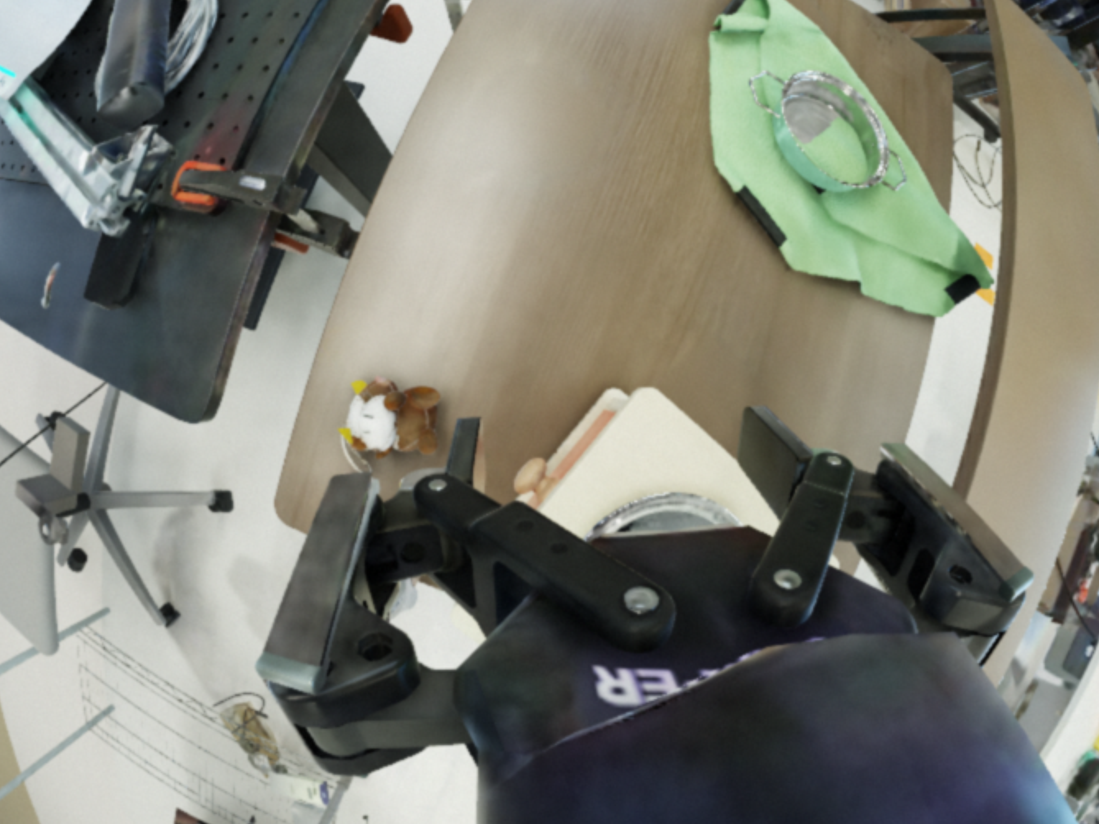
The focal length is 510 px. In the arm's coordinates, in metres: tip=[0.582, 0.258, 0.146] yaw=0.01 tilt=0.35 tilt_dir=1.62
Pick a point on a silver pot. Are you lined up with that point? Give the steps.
Silver pot: pixel (827, 102)
Spot straight below the gripper: (572, 401)
Gap right in the picture ≈ 0.226 m
Gap up in the picture ≈ 0.236 m
Picture right, in the arm's axes = (cos(yaw), sin(yaw)) = (cos(0.01), sin(0.01)) = (1.000, 0.010)
Picture up, in the arm's axes = (-sin(yaw), cos(yaw)) = (-0.010, 1.000)
Move = gap right × picture right + gap up × picture up = 0.226 × (1.000, 0.010) + 0.236 × (-0.010, 1.000) = (0.224, 0.238) m
Target = tip + move = (0.582, 0.258) + (0.224, 0.238) = (0.806, 0.496) m
Length of the move = √(0.224² + 0.238²) = 0.327 m
Lined up (within 0.02 m)? 0.327 ≥ 0.02, so no
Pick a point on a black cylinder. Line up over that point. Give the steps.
Black cylinder: pixel (143, 69)
Spot straight below the gripper: (572, 401)
Gap right in the picture ≈ -0.271 m
Gap up in the picture ≈ 0.244 m
Picture right, in the arm's axes = (cos(yaw), sin(yaw)) = (cos(0.01), sin(0.01)) = (1.000, 0.010)
Picture up, in the arm's axes = (-sin(yaw), cos(yaw)) = (-0.010, 1.000)
Move = gap right × picture right + gap up × picture up = -0.271 × (1.000, 0.010) + 0.244 × (-0.010, 1.000) = (-0.273, 0.241) m
Target = tip + move = (0.582, 0.258) + (-0.273, 0.241) = (0.309, 0.499) m
Length of the move = √((-0.273)² + 0.241²) = 0.364 m
Lined up to begin with (within 0.02 m)? 0.364 ≥ 0.02, so no
